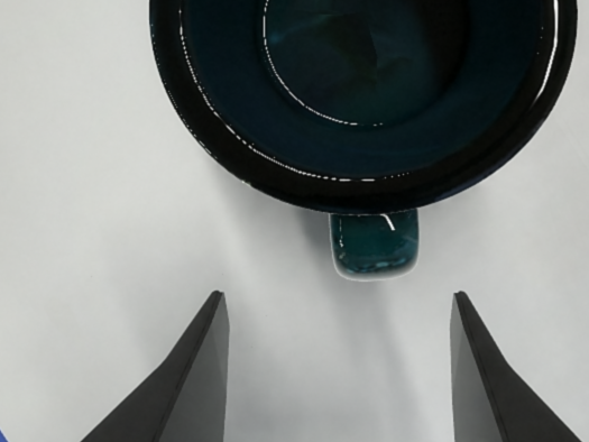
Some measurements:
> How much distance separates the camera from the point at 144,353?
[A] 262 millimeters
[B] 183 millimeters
[A] 262 millimeters
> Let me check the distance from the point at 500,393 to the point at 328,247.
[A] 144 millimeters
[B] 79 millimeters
[A] 144 millimeters
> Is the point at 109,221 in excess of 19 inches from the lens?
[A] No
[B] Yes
[A] No
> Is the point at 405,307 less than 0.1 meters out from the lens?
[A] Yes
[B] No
[B] No
